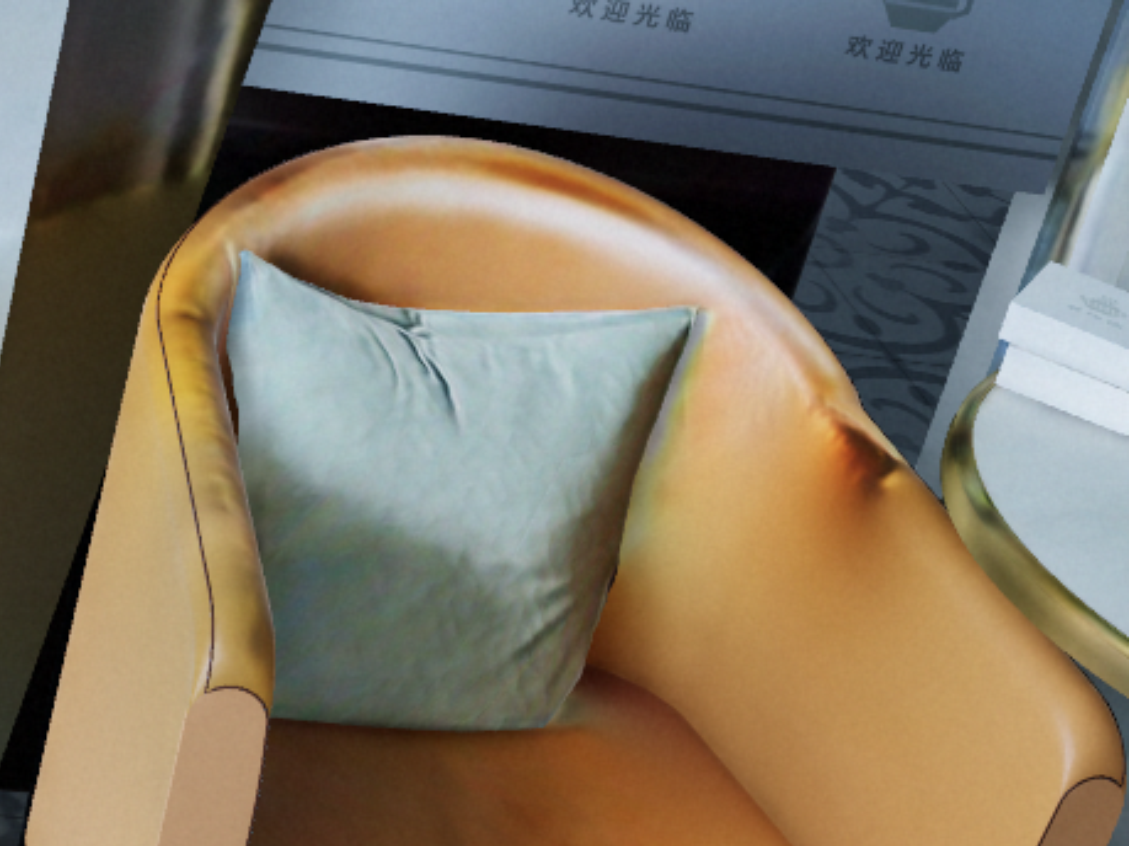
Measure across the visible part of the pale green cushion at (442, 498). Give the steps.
True span ~ 32.7 cm
Endpoints: (416, 729), (464, 312)
Span in the image = sqrt((464 - 416)**2 + (729 - 312)**2) = 420 px
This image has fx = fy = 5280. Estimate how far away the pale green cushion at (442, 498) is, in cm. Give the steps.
Distance from the camera = focal length * true span / span in the image = 5280 * 32.7 / 420 = 411.1 cm
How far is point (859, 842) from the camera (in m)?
3.982
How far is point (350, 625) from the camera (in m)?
3.985
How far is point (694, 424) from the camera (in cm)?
414.2
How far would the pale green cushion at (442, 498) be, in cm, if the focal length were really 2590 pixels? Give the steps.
Distance from the camera = focal length * true span / span in the image = 2590 * 32.7 / 420 = 201.7 cm
